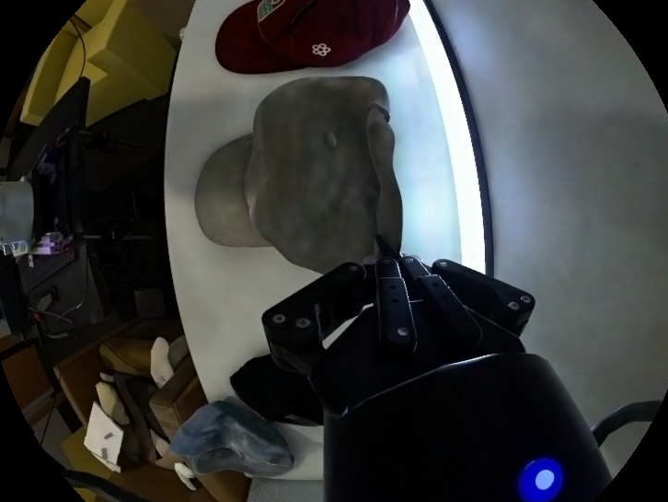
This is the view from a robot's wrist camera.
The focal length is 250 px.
How far off is the point at (297, 463) from whoever took this picture?
Answer: Approximately 342 millimeters.
How far is the grey cap located at (299, 195) from me, looking through this camera?
Answer: Approximately 169 millimeters.
From where the camera stands, is the point at (476, 356) or the point at (590, 240) closer?
Answer: The point at (476, 356).
the depth at the point at (351, 233)?
Answer: Approximately 191 millimeters.
Could you estimate how far the point at (186, 446) is from the camera?
Answer: Approximately 236 millimeters.
Does the camera see the point at (309, 166) at a greater distance than the point at (276, 13)? Yes or no?
Answer: No.
What is the true 3D distance from the point at (590, 240) to the point at (186, 446)?
Answer: Approximately 528 millimeters.
how far away is the grey cap located at (299, 195) from the point at (476, 356)
Answer: Approximately 144 millimeters.
